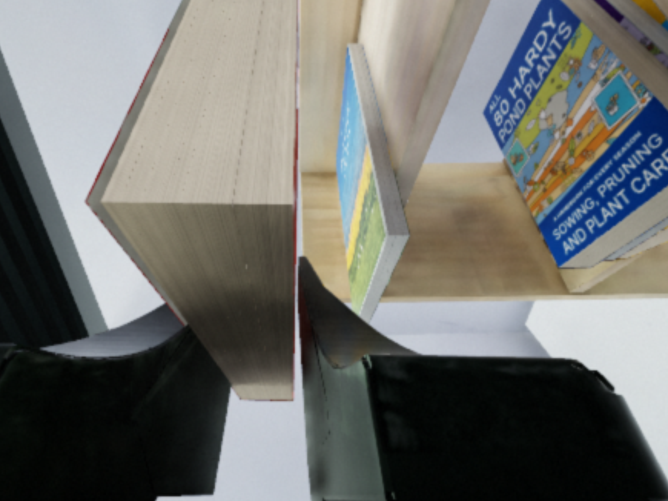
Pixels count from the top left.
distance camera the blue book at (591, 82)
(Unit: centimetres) Around 26.7 centimeters.
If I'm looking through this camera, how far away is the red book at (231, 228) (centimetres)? Around 4.2 centimeters.
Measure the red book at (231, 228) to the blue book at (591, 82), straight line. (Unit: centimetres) My estimate is 32.1 centimeters.
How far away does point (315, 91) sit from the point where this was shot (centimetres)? Point (315, 91) sits about 35.4 centimeters away.
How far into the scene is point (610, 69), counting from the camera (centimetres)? 25.2 centimeters, roughly.
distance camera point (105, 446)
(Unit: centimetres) The depth is 4.2 centimeters.
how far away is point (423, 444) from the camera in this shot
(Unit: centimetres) Looks like 2.6 centimeters.
